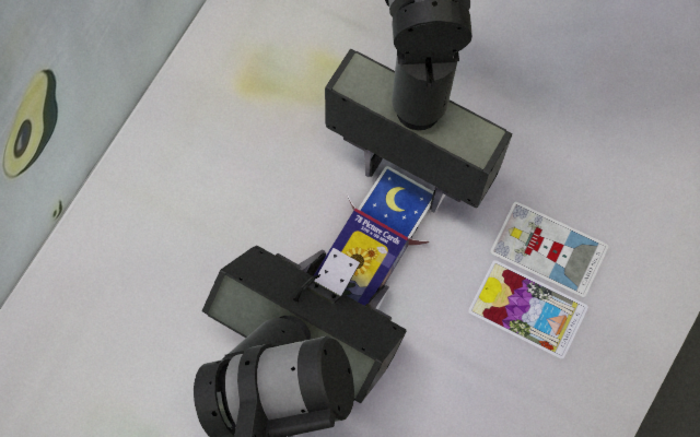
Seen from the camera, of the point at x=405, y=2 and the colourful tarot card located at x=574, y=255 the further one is the colourful tarot card located at x=574, y=255.
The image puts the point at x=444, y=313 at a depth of 117.9 cm.
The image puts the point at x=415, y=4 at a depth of 87.0 cm.
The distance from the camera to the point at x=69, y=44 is 104.9 cm.
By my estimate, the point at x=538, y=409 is 115.2 cm from the camera.
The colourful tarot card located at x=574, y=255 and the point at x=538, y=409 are 15.4 cm apart.
